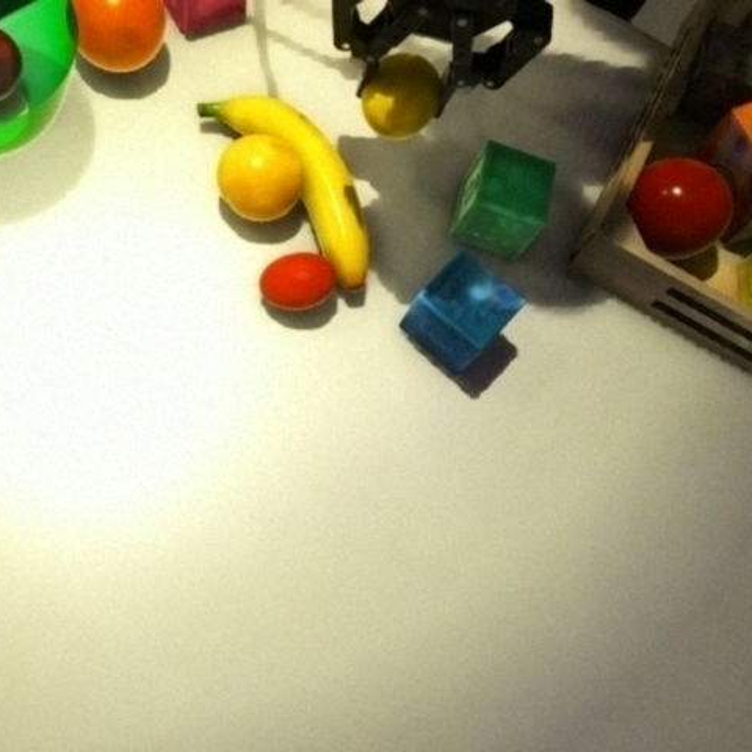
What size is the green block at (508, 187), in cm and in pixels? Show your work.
Physical size ≈ 7.4 cm
Edges: (488, 248), (521, 150)
Size in pixels = √((521 − 488)² + (248 − 150)²) = 103 px
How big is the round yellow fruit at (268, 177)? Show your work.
Physical size ≈ 6.1 cm
Edges: (216, 177), (303, 177)
Size in pixels = 303 − 216 = 87 px
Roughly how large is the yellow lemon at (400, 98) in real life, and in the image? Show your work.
Physical size ≈ 5.9 cm
Edges: (379, 136), (424, 58)
Size in pixels = √((424 − 379)² + (136 − 58)²) = 90 px
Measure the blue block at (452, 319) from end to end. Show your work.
Physical size ≈ 7.1 cm
Edges: (425, 349), (495, 274)
Size in pixels = √((495 − 425)² + (349 − 274)²) = 103 px
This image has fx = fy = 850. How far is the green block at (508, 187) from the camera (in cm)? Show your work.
Distance from the camera = focal length × physical size ÷ size in pixels = 850 × 7.4 ÷ 103 = 61.1 cm
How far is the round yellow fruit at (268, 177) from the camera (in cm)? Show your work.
Distance from the camera = focal length × physical size ÷ size in pixels = 850 × 6.1 ÷ 87 = 59.6 cm
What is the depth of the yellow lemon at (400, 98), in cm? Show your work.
Distance from the camera = focal length × physical size ÷ size in pixels = 850 × 5.9 ÷ 90 = 55.7 cm
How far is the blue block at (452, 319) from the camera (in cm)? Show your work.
Distance from the camera = focal length × physical size ÷ size in pixels = 850 × 7.1 ÷ 103 = 58.6 cm
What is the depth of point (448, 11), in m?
0.519
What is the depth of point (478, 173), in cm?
62.0
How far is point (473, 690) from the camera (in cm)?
54.0
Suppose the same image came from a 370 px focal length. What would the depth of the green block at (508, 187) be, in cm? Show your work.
Distance from the camera = focal length × physical size ÷ size in pixels = 370 × 7.4 ÷ 103 = 26.6 cm
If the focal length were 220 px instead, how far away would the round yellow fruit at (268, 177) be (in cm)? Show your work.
Distance from the camera = focal length × physical size ÷ size in pixels = 220 × 6.1 ÷ 87 = 15.4 cm
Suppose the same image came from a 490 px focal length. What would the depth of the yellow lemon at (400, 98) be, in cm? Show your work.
Distance from the camera = focal length × physical size ÷ size in pixels = 490 × 5.9 ÷ 90 = 32.1 cm
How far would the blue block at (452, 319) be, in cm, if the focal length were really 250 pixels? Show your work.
Distance from the camera = focal length × physical size ÷ size in pixels = 250 × 7.1 ÷ 103 = 17.2 cm
